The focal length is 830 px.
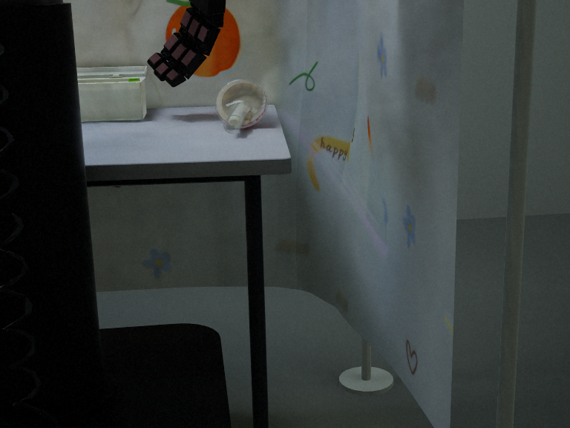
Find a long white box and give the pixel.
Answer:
[118, 96]

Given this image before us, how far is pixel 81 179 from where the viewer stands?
1.141m

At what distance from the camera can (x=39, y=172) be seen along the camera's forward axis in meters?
1.079

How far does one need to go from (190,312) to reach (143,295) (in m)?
0.235

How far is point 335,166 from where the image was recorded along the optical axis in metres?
1.745

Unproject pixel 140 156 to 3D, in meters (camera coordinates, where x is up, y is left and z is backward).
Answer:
(0.090, 0.226, -1.312)

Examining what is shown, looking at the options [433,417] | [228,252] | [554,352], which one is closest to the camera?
[433,417]

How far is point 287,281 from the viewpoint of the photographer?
1909mm

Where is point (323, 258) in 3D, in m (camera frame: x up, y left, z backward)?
(-0.096, -0.083, -1.809)

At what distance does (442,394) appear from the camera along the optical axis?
1249 mm

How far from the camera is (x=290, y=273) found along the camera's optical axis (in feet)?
6.236

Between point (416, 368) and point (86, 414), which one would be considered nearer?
point (86, 414)

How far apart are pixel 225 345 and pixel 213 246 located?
568 millimetres

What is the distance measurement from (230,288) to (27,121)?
1815 millimetres

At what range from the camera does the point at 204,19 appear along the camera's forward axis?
1613 mm

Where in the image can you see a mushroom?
(235, 100)

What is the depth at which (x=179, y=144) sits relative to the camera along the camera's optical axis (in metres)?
1.401

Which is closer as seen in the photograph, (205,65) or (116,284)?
(205,65)

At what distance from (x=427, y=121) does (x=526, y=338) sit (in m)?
1.339
